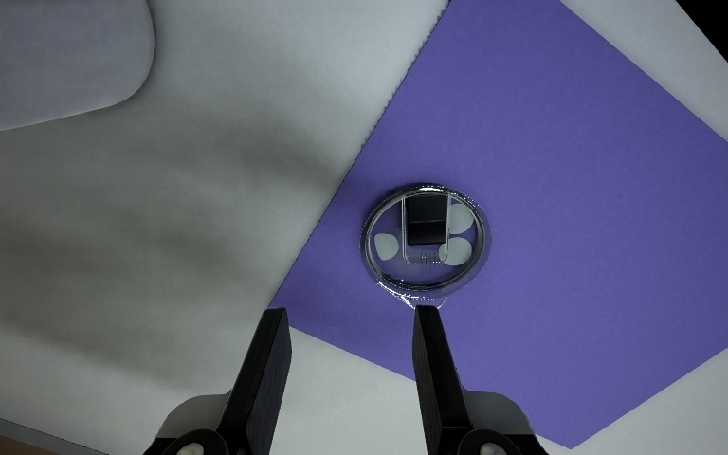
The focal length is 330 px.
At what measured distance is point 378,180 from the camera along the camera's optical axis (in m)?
0.204

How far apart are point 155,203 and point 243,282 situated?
0.078m

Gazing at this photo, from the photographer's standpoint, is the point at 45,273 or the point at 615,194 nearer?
the point at 615,194

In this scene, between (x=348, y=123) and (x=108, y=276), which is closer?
(x=348, y=123)

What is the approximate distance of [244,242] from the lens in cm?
22.9

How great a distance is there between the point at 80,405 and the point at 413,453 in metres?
0.324

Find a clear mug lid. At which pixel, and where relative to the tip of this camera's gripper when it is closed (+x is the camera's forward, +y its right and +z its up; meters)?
(437, 251), offset (0.117, 0.053, 0.015)

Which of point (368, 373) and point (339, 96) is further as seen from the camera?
point (368, 373)

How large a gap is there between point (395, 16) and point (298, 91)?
0.063m

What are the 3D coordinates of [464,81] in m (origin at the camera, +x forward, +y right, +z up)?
(0.178, 0.053, 0.078)

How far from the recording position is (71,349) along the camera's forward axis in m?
0.279

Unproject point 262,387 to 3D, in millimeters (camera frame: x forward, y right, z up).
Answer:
(76, -23, -37)

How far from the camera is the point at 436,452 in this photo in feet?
0.233

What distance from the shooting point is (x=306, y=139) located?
7.74 inches

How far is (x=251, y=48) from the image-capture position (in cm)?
17.5

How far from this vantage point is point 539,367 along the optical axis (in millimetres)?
276

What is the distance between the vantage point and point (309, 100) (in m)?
0.187

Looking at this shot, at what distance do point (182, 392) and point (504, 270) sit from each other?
29.7cm
